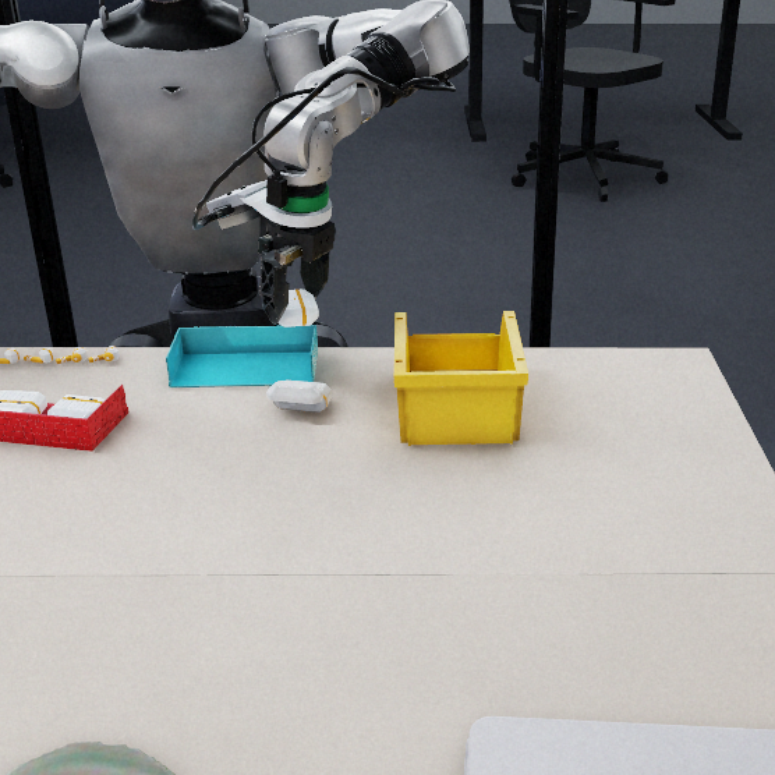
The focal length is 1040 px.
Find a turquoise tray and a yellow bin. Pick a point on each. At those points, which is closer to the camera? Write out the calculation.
Turquoise tray: at (286, 351), depth ≈ 112.9 cm
Yellow bin: at (448, 372), depth ≈ 92.3 cm
Compare the depths: 92.3 < 112.9
Answer: yellow bin
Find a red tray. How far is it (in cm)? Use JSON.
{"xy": [49, 431], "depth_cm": 94.5}
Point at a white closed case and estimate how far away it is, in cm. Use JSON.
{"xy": [301, 303], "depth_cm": 101.8}
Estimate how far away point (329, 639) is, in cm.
72.9
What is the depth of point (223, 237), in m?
1.23
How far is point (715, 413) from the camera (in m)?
1.02
